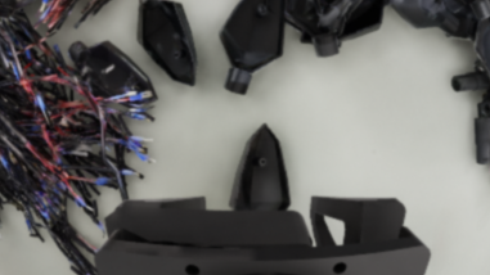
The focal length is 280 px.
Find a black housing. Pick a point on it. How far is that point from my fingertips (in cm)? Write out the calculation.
Where the fingertips would meet: at (258, 206), depth: about 17.3 cm
Black housing: at (238, 39), depth: about 19.9 cm
Ahead = object depth - fingertip depth = 19.9 - 17.3 = 2.6 cm
Right of the fingertips: about -1.4 cm
Down from the fingertips: about -11.7 cm
Total distance = sqrt(ahead^2 + right^2 + down^2) = sqrt(2.6^2 + (-1.4)^2 + (-11.7)^2) = 12.1 cm
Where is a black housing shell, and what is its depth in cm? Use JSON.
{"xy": [268, 189], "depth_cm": 20.9}
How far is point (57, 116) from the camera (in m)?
0.18
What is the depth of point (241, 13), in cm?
19.3
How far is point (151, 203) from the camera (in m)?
0.10
